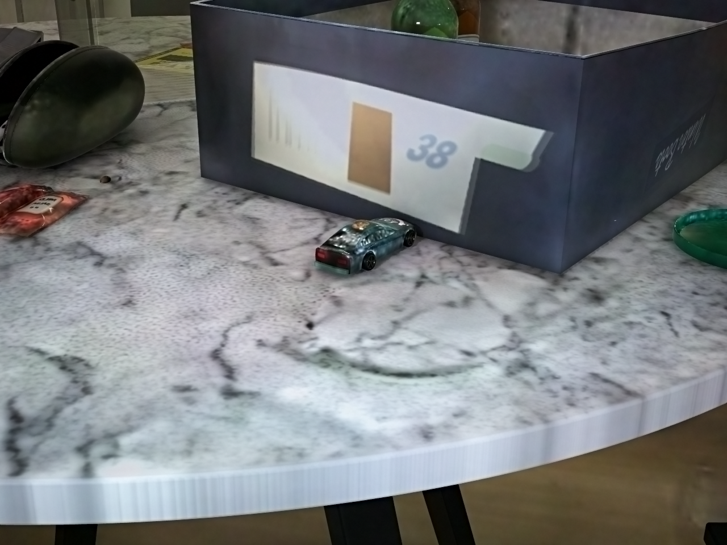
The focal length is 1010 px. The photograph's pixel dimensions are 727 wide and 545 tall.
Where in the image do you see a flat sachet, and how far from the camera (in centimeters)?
[17, 222], 58.9 centimeters

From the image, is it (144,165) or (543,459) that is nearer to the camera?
(543,459)

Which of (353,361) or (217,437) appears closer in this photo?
(217,437)

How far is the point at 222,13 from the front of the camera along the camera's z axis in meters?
0.620

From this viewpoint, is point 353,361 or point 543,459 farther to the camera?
point 353,361

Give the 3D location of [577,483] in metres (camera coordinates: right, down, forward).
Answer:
(0.351, 0.345, 1.645)

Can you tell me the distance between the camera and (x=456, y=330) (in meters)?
0.478

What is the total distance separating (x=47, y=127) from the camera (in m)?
0.663

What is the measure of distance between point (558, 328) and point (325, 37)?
221mm

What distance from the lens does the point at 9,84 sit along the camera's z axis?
734 mm

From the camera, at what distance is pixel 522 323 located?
0.486m

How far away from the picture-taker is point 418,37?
545 mm

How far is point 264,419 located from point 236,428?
1.2 centimetres

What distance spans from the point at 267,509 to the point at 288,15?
0.436m

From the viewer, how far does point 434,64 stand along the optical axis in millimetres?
542

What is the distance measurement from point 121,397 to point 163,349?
0.144ft

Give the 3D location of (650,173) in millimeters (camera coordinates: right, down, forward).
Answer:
(173, -60, 606)

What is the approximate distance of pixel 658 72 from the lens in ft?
1.831
